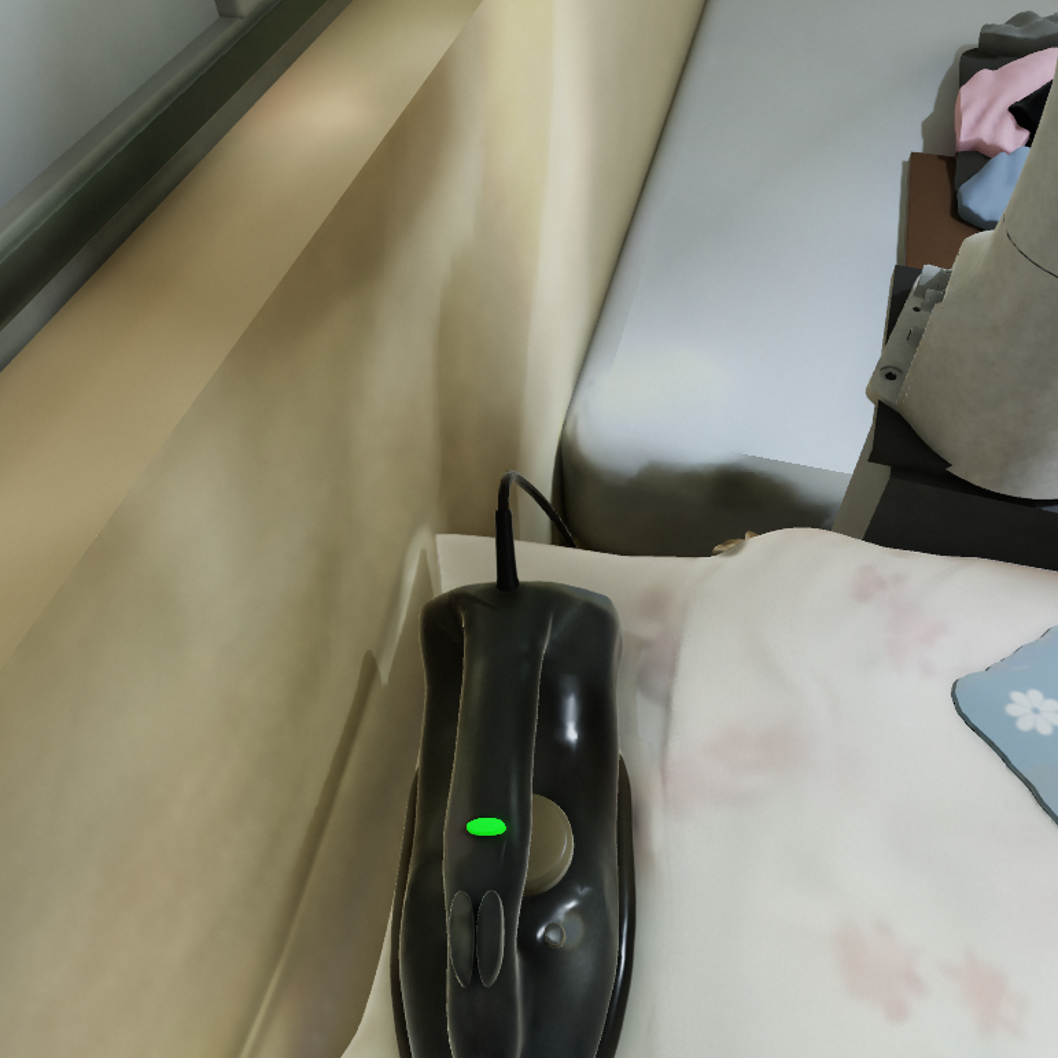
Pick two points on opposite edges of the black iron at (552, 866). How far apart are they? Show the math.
Real size ≈ 11.6 cm
Endpoints: (399, 860), (635, 870)
Size in pixels = √((635 - 399)² + (870 - 860)²) = 236 px
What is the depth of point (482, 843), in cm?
32.1
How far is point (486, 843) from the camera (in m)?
0.321
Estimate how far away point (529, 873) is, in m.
0.353
